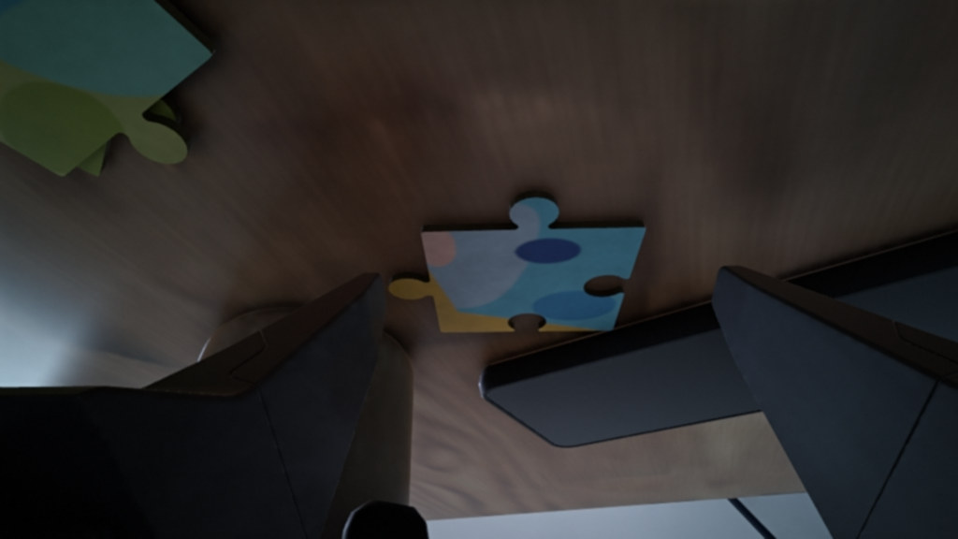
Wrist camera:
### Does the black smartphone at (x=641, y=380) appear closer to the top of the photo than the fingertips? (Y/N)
N.

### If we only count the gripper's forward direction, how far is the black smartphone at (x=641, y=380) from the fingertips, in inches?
About 1.6 in, forward only.

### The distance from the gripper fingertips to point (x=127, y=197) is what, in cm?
10.6 cm in a straight line.

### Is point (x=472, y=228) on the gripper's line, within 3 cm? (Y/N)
Y.

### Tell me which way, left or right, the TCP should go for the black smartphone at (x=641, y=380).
That's right.

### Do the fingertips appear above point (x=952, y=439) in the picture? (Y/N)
Y.

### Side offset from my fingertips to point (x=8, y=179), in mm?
Maybe 128 mm left.

